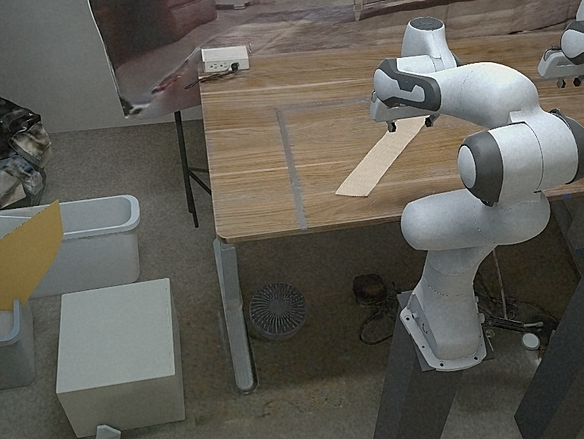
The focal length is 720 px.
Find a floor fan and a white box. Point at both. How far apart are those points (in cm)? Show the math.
Floor fan: at (278, 320), depth ≈ 257.0 cm
White box: at (144, 380), depth ≈ 211.8 cm
Offset in the image plane ≈ 35.2 cm
Depth offset = 257.0 − 211.8 = 45.2 cm
Distance = √(offset in the image plane² + depth offset²) = √(35.2² + 45.2²) = 57.3 cm
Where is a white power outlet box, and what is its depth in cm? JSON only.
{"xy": [221, 63], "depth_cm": 222.1}
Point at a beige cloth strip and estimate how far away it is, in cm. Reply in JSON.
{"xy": [395, 146], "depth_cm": 206.1}
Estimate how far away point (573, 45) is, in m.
1.61
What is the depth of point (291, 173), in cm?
195.8
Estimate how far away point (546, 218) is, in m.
1.16
